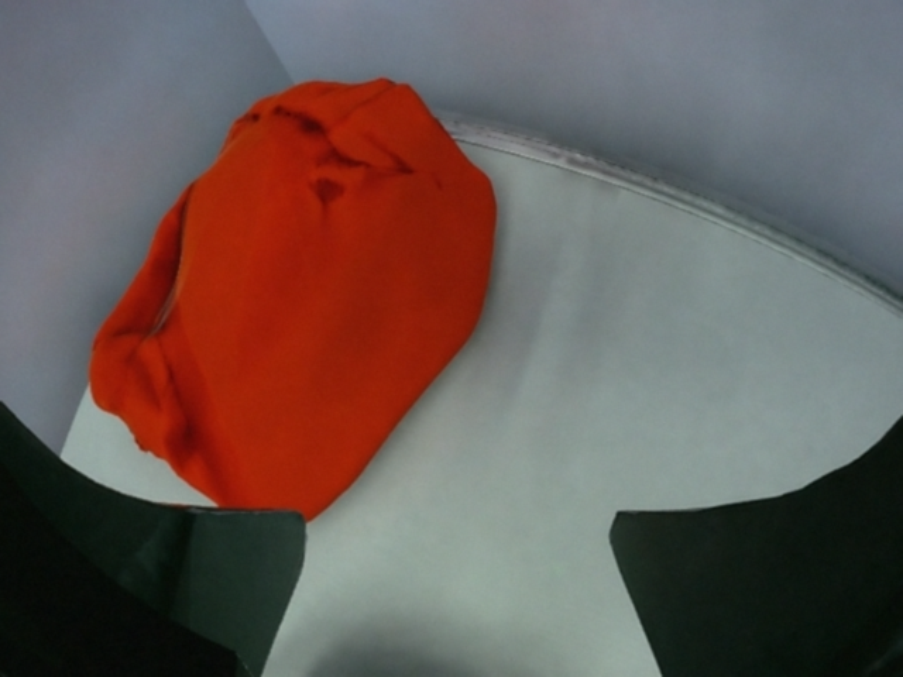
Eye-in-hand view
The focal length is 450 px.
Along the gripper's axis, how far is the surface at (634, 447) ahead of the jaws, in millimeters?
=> 97
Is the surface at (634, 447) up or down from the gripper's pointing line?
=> down
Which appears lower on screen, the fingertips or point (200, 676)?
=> Point (200, 676)
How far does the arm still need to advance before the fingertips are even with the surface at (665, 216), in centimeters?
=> 18.4
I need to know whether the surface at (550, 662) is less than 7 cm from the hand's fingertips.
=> No
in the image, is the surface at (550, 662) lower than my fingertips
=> Yes
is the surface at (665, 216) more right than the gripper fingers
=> Yes
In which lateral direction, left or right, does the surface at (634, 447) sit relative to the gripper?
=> right
